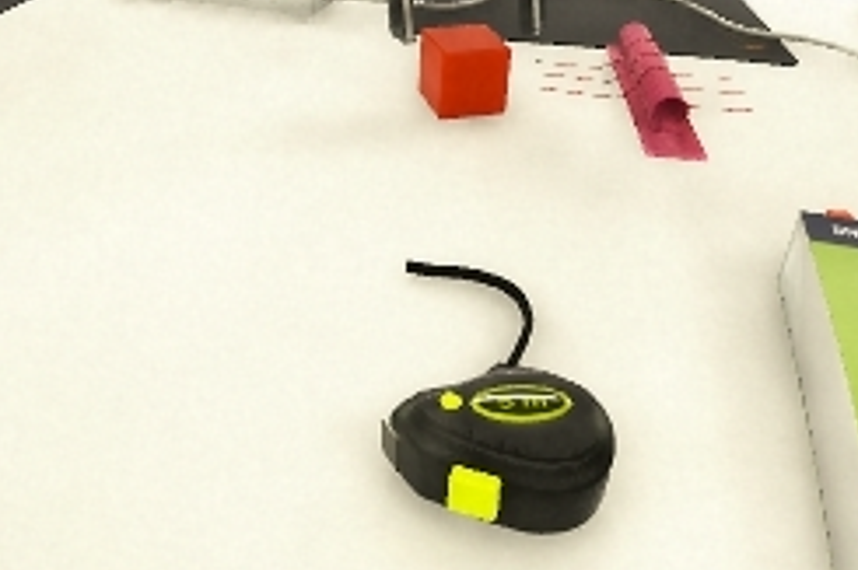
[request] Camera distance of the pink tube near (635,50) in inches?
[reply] Approx. 25.5 inches
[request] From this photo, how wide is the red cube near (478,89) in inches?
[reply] Approx. 2.5 inches
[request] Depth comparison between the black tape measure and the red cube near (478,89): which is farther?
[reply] The red cube
